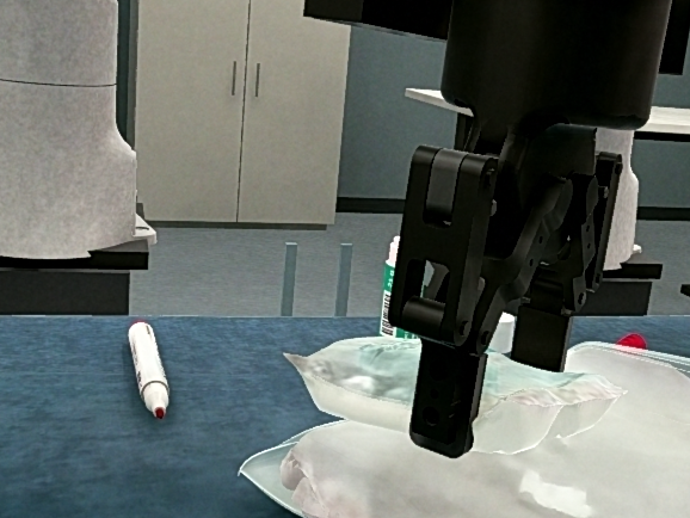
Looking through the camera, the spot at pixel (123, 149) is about 0.805m away.
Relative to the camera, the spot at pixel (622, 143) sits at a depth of 0.878m.
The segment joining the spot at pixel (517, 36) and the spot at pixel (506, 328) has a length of 0.384m.
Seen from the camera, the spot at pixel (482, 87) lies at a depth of 0.302m.
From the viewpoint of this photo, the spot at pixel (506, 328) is 0.652m away.
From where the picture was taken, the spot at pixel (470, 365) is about 0.307m away.
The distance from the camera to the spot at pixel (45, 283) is 0.767m.
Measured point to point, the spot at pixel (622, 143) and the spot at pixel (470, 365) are 0.631m apart.
